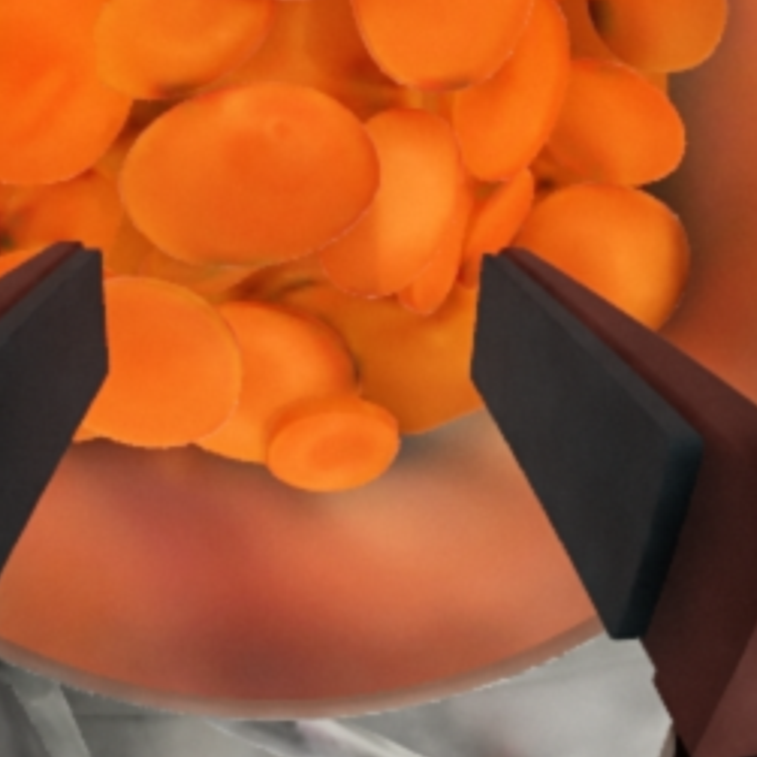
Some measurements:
The overall length of the carrot slice at pixel (260,188) works out to 45 millimeters.
Seen from the camera, the carrot slice at pixel (260,188) lies at a depth of 125 millimeters.
